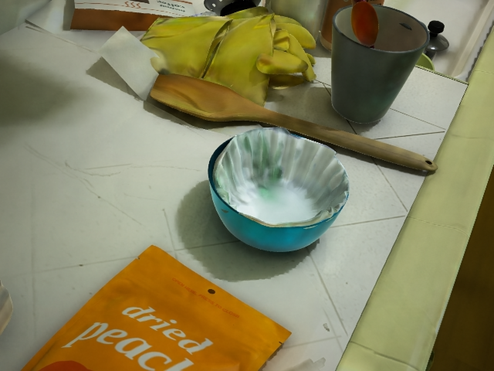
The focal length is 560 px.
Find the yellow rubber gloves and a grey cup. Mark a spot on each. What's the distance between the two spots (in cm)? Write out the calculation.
Yellow rubber gloves: pixel (258, 62), depth ≈ 60.8 cm
Grey cup: pixel (370, 76), depth ≈ 55.5 cm
Offset across the image ≈ 11.2 cm
Depth offset = 60.8 − 55.5 = 5.3 cm
Total distance = √(offset across the image² + depth offset²) = √(11.2² + 5.3²) = 12.4 cm
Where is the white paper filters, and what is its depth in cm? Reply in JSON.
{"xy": [287, 183], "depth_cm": 51.7}
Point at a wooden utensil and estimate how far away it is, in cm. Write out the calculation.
Pixel: (228, 105)
Edge pixels: (153, 84), (436, 169)
Apparent size = √((436 − 153)² + (169 − 84)²) = 295 px
True size ≈ 30.4 cm
Depth = focal length × true size / apparent size = 560 × 30.4 / 295 = 57.7 cm
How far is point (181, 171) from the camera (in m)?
0.530
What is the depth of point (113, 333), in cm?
36.6
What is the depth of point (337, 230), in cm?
49.7
